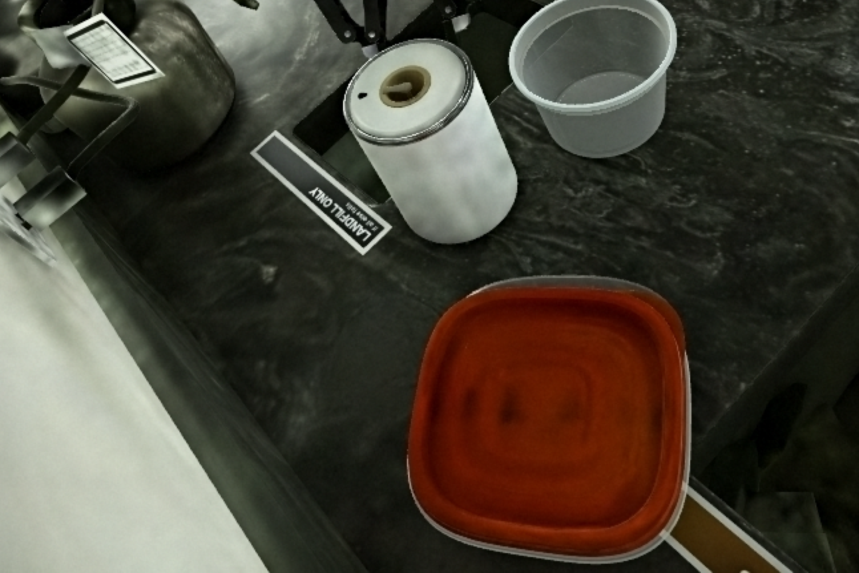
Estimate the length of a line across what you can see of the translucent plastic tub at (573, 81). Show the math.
Physical size ≈ 11.3 cm
Opposite edges: (509, 55), (666, 83)
Apparent size = √((666 − 509)² + (83 − 55)²) = 159 px
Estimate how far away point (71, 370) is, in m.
0.396
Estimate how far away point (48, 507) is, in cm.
26.3
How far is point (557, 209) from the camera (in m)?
0.585
